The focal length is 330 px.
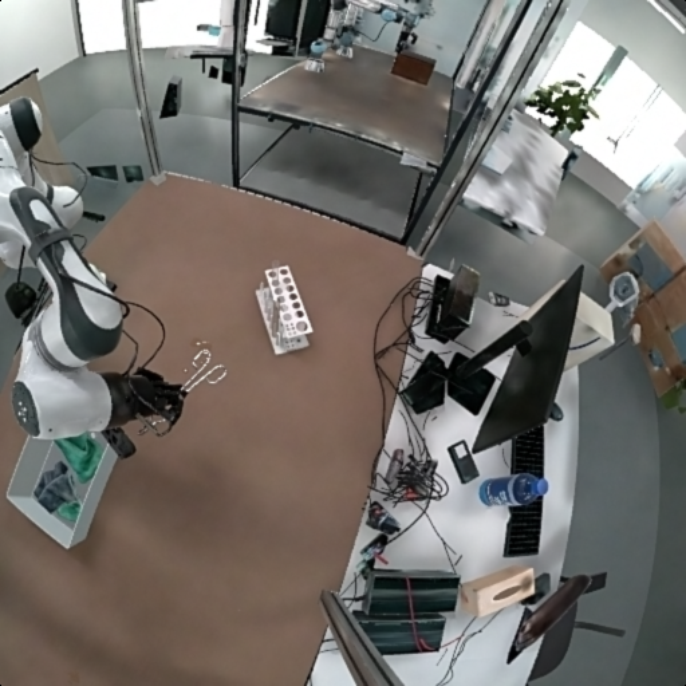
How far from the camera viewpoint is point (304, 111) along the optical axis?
1428 mm

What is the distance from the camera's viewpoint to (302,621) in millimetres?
629

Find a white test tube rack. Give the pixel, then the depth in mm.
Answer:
[280,345], 934 mm

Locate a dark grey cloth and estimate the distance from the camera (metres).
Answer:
(50, 496), 0.563 metres

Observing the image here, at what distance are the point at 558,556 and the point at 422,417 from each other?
73.0 centimetres

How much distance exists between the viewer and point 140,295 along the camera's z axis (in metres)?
0.908

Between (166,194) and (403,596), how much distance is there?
1.551 meters

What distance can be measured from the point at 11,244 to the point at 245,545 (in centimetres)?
91.6

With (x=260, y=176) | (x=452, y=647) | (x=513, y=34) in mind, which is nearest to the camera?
(x=452, y=647)

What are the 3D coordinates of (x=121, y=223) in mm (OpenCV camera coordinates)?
(-835, -451, 1007)

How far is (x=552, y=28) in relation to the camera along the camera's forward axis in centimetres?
39.4

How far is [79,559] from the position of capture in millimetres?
552

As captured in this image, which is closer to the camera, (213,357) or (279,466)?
(279,466)

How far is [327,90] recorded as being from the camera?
1606 mm

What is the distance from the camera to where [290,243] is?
110.4cm

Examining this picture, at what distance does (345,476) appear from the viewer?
2.689 feet

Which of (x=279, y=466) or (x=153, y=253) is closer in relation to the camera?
(x=279, y=466)

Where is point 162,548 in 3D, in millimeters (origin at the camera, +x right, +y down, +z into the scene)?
(-450, 513, 637)

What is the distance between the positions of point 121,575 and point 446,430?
100.4 cm
